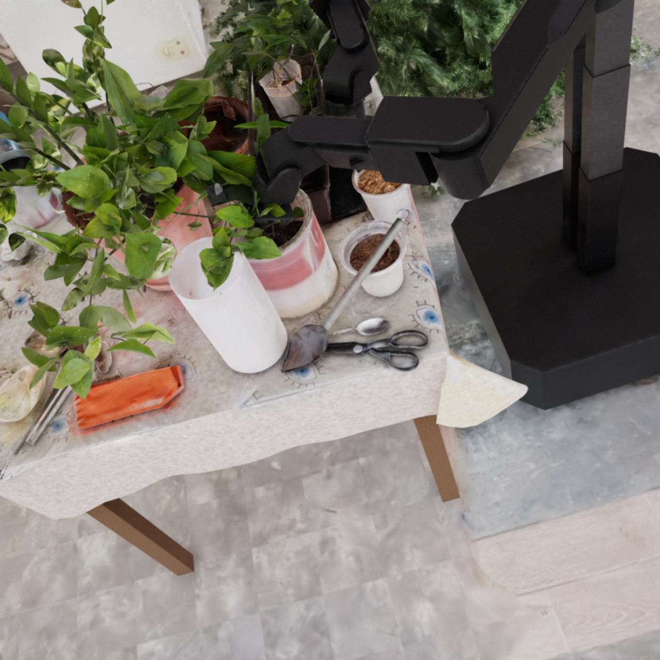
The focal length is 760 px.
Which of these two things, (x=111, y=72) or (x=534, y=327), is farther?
(x=534, y=327)

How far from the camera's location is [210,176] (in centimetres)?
123.2

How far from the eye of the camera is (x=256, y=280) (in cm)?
126.3

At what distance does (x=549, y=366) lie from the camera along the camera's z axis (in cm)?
186.9

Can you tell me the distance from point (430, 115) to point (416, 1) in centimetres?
134.6

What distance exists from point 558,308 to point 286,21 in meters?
0.969

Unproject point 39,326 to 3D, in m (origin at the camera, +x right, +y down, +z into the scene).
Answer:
(-0.393, -0.005, 1.034)

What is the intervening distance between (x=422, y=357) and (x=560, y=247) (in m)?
0.903

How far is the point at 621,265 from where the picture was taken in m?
1.974

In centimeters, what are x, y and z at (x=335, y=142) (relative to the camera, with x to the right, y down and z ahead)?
(0.9, -27.3, 111.0)

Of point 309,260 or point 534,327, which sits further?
point 534,327

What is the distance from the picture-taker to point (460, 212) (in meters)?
2.205

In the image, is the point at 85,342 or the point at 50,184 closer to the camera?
the point at 85,342

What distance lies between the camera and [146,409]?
139.9cm

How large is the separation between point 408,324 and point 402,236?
0.156 meters

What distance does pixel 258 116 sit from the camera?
1.518m

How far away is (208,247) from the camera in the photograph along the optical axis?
1.283 metres
